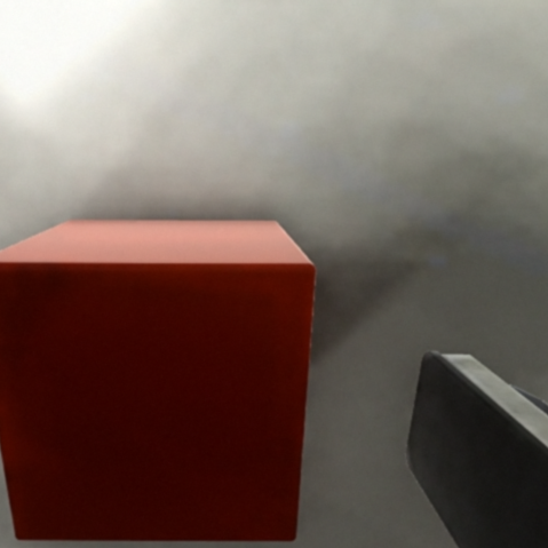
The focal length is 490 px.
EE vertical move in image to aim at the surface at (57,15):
Up
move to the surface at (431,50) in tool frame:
5.4 centimetres to the right, 6.1 centimetres up, 3.0 centimetres forward
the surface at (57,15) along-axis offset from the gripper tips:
3.0 centimetres
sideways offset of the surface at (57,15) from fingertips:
2.4 centimetres to the left
